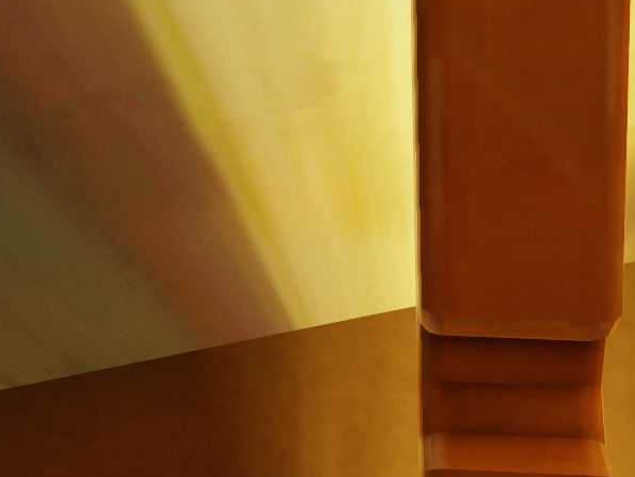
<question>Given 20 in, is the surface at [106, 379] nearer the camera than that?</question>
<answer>no</answer>
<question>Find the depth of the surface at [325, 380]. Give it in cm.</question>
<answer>Seen from the camera, the surface at [325, 380] lies at a depth of 117.6 cm.</answer>
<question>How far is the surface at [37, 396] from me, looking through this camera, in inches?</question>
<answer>The z-distance from the camera to the surface at [37, 396] is 48.0 in.</answer>
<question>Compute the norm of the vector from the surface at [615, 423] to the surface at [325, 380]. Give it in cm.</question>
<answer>Straight-line distance, the surface at [615, 423] to the surface at [325, 380]: 36.3 cm.</answer>
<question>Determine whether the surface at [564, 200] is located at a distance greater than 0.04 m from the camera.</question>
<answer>yes</answer>
